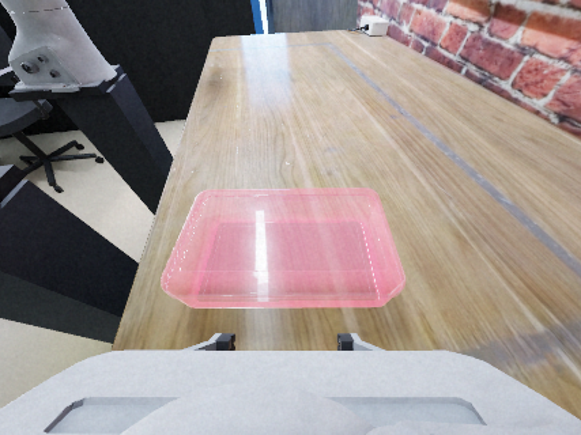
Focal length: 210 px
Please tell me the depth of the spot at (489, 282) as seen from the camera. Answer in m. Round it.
approximately 0.22 m
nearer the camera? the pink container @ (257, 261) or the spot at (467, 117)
the pink container @ (257, 261)
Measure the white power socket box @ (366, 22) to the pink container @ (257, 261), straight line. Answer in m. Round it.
approximately 1.18 m
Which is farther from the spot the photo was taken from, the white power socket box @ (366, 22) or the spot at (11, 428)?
the white power socket box @ (366, 22)
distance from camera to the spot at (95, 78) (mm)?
approximately 578 mm
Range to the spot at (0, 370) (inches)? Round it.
approximately 38 in
